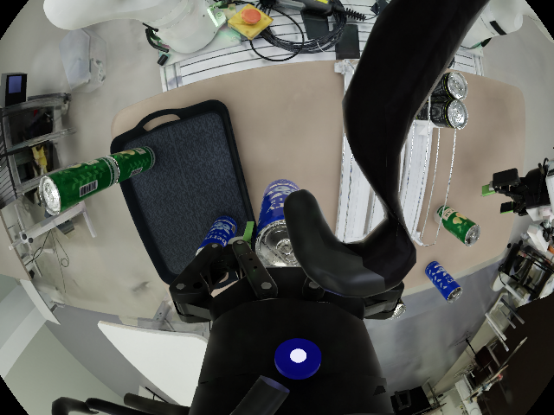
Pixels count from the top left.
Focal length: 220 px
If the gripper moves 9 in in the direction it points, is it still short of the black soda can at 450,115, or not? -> No
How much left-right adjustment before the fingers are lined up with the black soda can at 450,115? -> Right 11.2 in
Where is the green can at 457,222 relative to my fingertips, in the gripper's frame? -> Right 15.3 in / down 2.8 in / forward 5.9 in
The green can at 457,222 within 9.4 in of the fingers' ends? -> No
